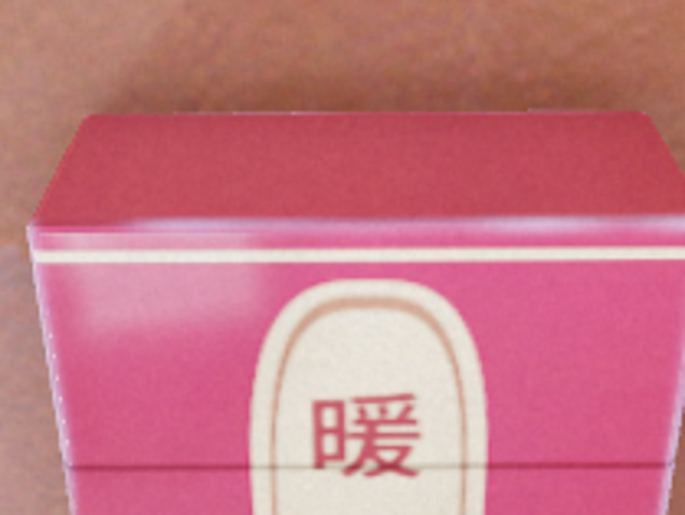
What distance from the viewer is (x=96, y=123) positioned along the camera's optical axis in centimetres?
10.7

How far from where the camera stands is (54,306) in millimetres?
94

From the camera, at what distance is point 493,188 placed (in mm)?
95

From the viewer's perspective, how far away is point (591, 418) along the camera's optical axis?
100 mm

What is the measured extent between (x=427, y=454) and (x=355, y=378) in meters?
0.010

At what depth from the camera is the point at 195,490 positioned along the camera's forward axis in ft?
0.342

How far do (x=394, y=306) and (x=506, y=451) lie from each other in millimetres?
18

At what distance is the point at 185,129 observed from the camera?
0.347ft

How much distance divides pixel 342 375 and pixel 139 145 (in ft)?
0.092

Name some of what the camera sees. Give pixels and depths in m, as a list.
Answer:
- red cigarette pack (437, 395): 0.099 m

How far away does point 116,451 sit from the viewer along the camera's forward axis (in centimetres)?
10.2

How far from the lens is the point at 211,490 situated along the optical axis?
0.342 ft

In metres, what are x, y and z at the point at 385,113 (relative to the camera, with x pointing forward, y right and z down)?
(0.109, 0.004, -0.014)

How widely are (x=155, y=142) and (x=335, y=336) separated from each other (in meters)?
0.025

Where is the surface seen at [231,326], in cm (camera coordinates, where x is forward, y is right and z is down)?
(9.5, -0.9, 0.6)
